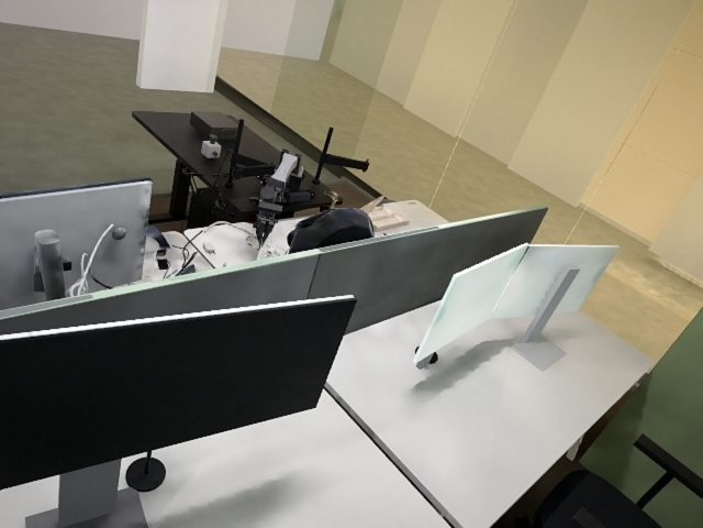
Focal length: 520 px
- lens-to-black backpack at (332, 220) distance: 1.6 m.
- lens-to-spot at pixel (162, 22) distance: 3.1 m.
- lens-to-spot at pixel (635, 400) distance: 2.5 m.
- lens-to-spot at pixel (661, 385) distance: 2.4 m.
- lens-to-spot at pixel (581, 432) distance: 1.9 m.
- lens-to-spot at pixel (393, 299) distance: 2.0 m.
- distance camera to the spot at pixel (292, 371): 1.1 m.
